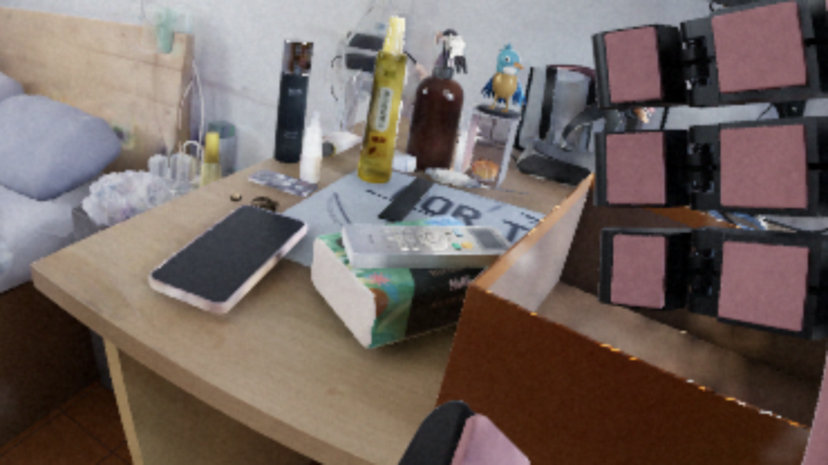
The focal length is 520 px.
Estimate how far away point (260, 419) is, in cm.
29.9
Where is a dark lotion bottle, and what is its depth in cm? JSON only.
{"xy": [292, 115], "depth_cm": 68.1}
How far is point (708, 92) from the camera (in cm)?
13.9
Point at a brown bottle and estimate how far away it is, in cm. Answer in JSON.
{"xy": [441, 90], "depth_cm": 71.5}
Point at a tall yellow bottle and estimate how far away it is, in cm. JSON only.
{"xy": [383, 126], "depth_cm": 64.6}
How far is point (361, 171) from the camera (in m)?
0.67
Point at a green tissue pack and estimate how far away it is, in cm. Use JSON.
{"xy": [421, 293], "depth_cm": 36.2}
